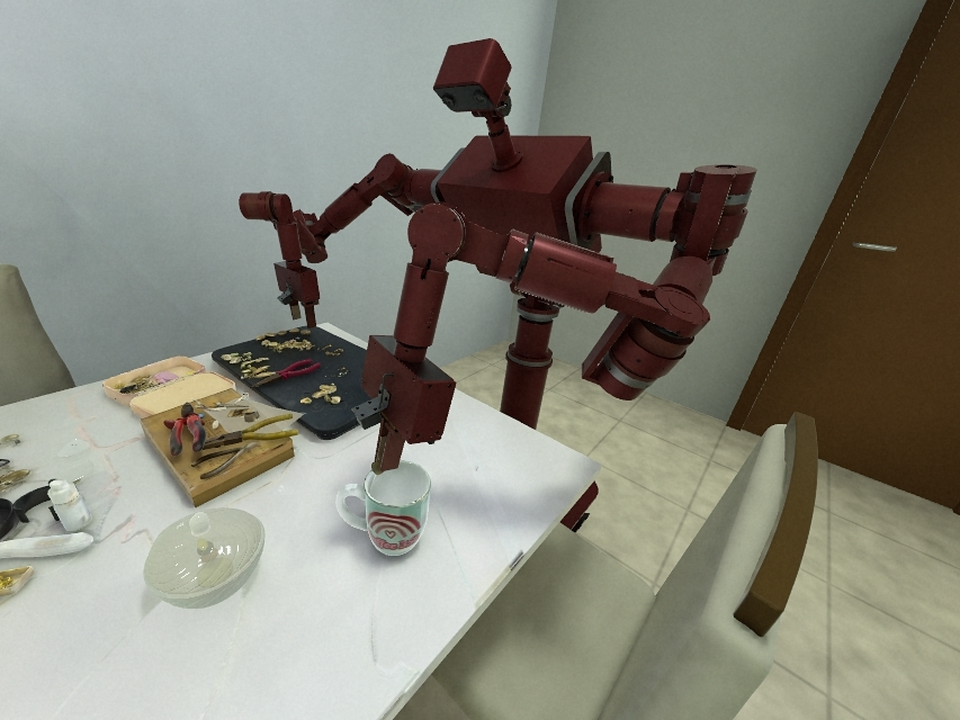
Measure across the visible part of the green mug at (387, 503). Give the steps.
Physical size ≈ 11.2 cm
Opposite edges: (365, 530), (420, 466)
Size in the image = √((420 − 365)² + (530 − 466)²) = 84 px
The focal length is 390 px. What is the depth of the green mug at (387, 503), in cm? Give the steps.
Distance from the camera = focal length × physical size ÷ size in the image = 390 × 11.2 ÷ 84 = 52.0 cm
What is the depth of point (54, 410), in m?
0.753
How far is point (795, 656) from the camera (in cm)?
112.9
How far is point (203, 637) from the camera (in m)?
0.419
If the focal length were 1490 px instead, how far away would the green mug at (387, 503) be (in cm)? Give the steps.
Distance from the camera = focal length × physical size ÷ size in the image = 1490 × 11.2 ÷ 84 = 198.7 cm
